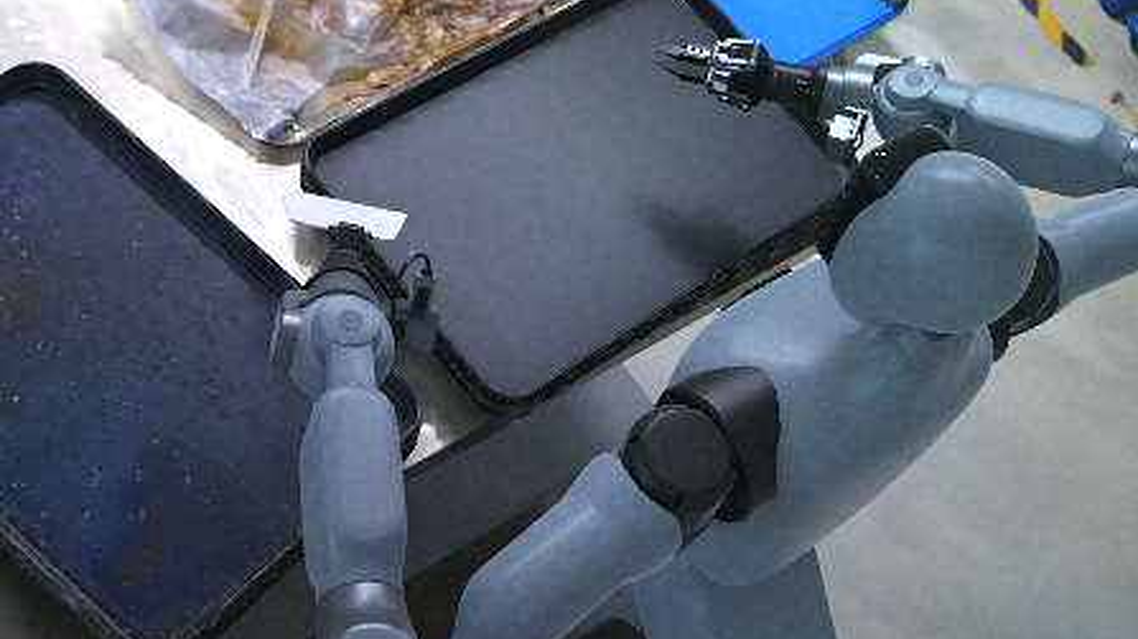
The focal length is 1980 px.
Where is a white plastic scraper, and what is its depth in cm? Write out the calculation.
Position in the image: (390, 222)
Edges: (285, 205), (401, 229)
Size in pixels = sqrt((401 - 285)**2 + (229 - 205)**2) = 118 px
Actual size ~ 12.3 cm
Depth = focal length * actual size / size in pixels = 1980 * 12.3 / 118 = 206.4 cm
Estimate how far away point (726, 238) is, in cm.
235.7
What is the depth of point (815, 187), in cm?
243.5
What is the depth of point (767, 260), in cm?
241.2
